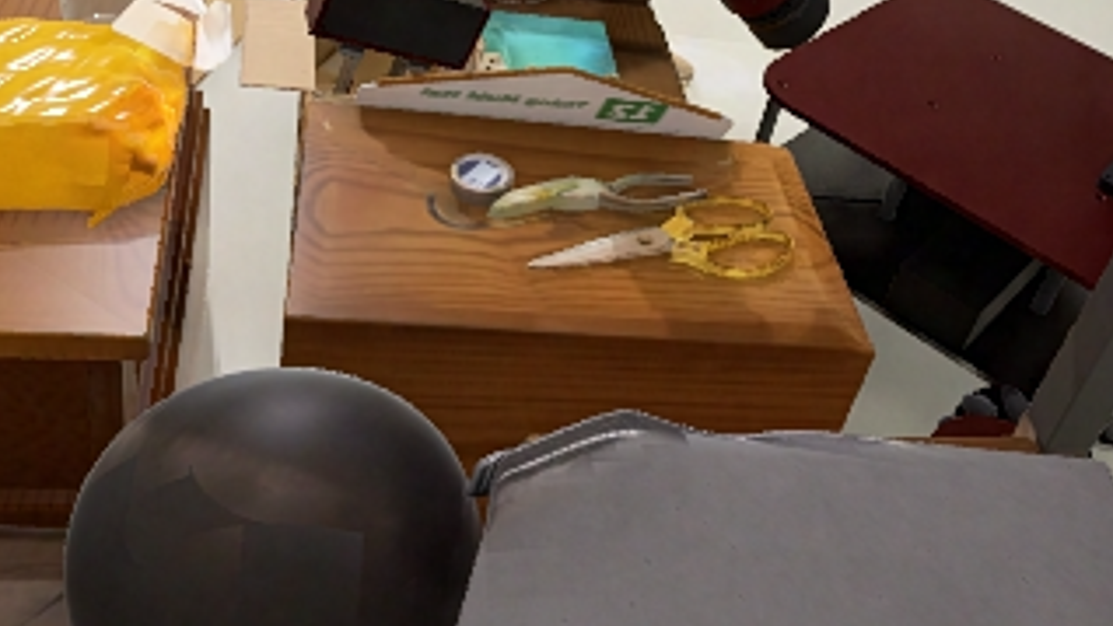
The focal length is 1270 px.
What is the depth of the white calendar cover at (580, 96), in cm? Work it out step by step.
True size ≈ 28.5 cm
Edge pixels: (381, 78), (710, 109)
Apparent size = √((710 − 381)² + (109 − 78)²) = 330 px
Depth = focal length × true size ÷ apparent size = 1270 × 28.5 ÷ 330 = 109.7 cm
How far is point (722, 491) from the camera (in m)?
0.743
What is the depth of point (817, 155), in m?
1.769
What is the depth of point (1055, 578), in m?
0.778
